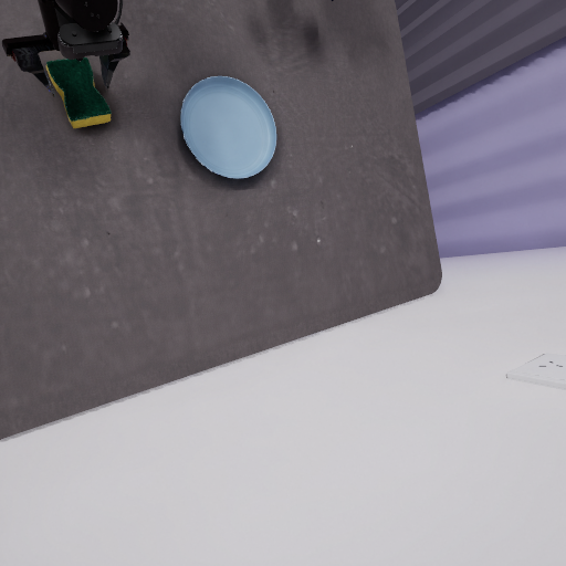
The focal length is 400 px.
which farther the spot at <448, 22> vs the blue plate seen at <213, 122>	the spot at <448, 22>
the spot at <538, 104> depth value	4.8 feet
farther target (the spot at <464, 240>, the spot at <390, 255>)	the spot at <464, 240>
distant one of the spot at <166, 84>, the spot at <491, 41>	the spot at <491, 41>
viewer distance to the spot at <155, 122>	2.4 feet
